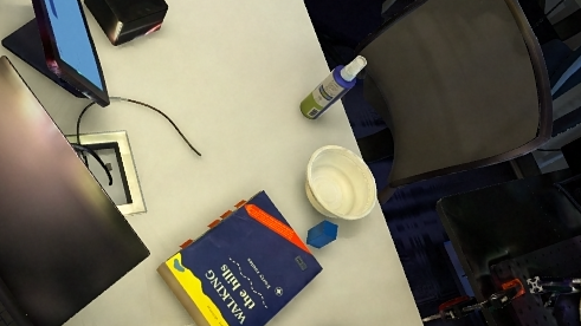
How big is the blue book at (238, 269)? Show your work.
True size: about 17.9 cm
Opposite edges: (208, 229), (274, 316)
Size in pixels = sqrt((274 - 208)^2 + (316 - 229)^2) = 109 px
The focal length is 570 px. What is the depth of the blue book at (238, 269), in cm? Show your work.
Depth = focal length * true size / size in pixels = 570 * 17.9 / 109 = 93.6 cm
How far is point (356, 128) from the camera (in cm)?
232.6
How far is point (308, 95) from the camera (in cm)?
119.6
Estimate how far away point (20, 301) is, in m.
0.820
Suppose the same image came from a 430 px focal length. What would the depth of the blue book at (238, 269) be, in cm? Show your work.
Depth = focal length * true size / size in pixels = 430 * 17.9 / 109 = 70.6 cm
